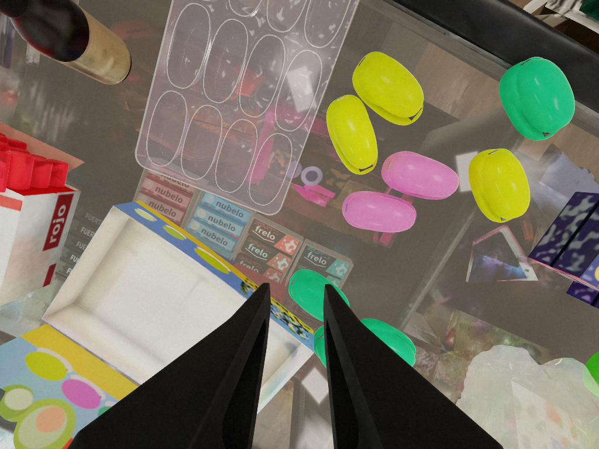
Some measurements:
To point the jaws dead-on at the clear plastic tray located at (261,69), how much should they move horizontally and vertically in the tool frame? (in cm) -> The sideways and vertical offset from the gripper's axis to the clear plastic tray located at (261,69) is 3.2 centimetres left and 9.3 centimetres up.
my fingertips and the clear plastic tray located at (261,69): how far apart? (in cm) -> About 17.7 centimetres from the clear plastic tray located at (261,69).
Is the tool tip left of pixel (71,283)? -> nope
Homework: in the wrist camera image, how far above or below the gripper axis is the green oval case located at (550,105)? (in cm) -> Jog 7.0 centimetres up.
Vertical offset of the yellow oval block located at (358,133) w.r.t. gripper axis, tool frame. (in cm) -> Approximately 5.3 centimetres up.
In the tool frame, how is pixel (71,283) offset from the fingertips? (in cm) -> In the tool frame, the offset from the fingertips to pixel (71,283) is 19.3 centimetres left, 6.5 centimetres down and 7.8 centimetres forward.
